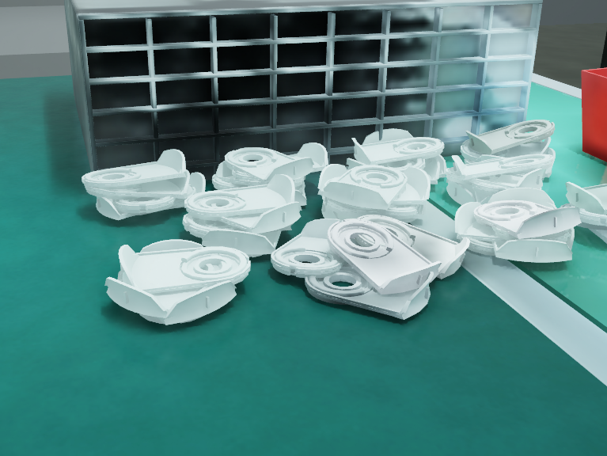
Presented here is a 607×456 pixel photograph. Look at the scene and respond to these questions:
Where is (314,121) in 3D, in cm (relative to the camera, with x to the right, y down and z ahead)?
(1.1, -10.7, 75.7)

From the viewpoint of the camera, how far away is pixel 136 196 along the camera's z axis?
64.1 cm

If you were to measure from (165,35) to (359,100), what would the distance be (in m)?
0.206

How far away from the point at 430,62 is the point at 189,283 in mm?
387

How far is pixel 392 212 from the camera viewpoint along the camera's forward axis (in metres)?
0.625

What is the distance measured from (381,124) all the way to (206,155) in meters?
0.181

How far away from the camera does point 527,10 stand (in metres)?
0.784

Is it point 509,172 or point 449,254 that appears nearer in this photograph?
point 449,254

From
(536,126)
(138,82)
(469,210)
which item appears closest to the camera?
(469,210)

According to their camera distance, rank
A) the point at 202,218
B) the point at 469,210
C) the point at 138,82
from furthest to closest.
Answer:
the point at 138,82
the point at 469,210
the point at 202,218

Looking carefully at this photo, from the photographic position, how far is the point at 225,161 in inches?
27.85

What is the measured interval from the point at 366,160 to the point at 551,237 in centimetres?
21.0

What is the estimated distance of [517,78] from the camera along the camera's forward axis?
0.813 meters

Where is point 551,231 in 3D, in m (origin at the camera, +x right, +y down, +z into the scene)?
(0.186, 0.003, 0.563)

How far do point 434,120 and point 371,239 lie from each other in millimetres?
272

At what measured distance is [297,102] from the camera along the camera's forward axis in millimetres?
743

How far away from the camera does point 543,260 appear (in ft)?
1.861

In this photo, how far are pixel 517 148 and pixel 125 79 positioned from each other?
403 millimetres

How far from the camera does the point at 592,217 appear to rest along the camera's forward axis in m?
0.605

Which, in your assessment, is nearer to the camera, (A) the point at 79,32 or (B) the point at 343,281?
(B) the point at 343,281

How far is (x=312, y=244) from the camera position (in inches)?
23.53

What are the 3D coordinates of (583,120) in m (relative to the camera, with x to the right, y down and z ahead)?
(0.314, -0.120, 0.841)

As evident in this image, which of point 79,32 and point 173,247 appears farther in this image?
point 79,32
